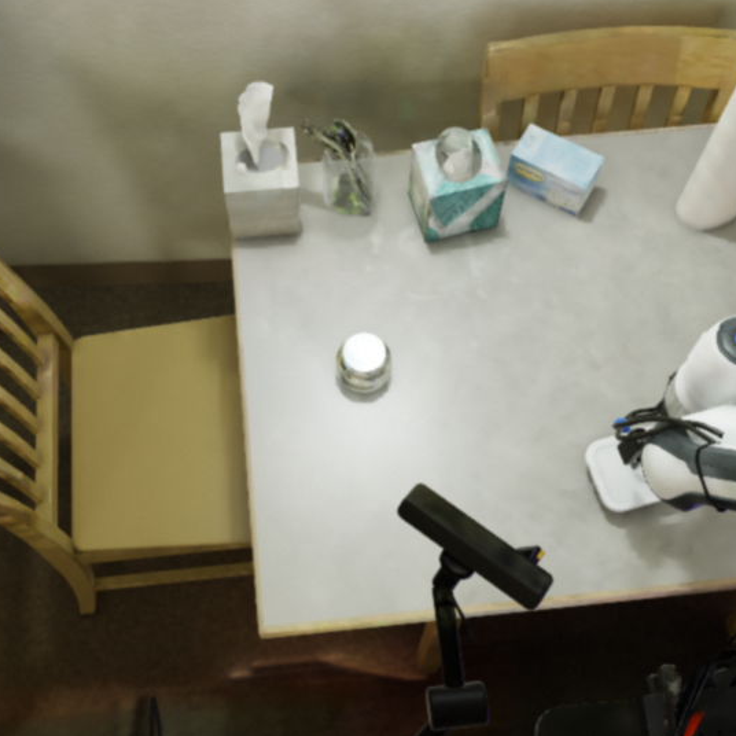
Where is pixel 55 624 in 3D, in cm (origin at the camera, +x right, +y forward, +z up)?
(-63.9, 216.6, -52.4)

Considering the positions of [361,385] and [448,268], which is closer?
[361,385]

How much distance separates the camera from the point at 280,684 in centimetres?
212.3

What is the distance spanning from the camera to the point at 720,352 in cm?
112.1

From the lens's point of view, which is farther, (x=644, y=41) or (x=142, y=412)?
(x=142, y=412)

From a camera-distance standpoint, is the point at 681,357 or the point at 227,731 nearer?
the point at 681,357

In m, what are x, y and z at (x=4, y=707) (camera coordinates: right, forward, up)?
(-0.720, 2.098, -0.674)

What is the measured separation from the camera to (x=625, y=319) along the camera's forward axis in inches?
63.78

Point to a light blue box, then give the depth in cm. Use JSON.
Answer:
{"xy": [562, 159], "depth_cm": 164.1}

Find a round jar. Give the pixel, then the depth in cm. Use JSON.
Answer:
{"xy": [370, 381], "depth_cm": 152.8}

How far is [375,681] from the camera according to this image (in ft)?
6.981

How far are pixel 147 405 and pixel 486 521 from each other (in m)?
0.696

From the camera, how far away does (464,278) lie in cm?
164.6

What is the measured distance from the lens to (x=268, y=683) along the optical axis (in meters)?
2.124

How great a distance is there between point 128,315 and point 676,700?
154.1 cm

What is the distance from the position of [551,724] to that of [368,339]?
580mm

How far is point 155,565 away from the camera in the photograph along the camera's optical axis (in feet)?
7.280

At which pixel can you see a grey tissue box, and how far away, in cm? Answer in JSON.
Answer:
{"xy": [250, 164], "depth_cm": 157.4}

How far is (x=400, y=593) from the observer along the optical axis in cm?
144.5

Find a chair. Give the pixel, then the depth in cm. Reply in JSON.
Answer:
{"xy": [180, 442], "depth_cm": 185.3}

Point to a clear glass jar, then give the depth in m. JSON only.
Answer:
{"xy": [356, 188], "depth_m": 1.605}

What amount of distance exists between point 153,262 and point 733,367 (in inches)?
61.92
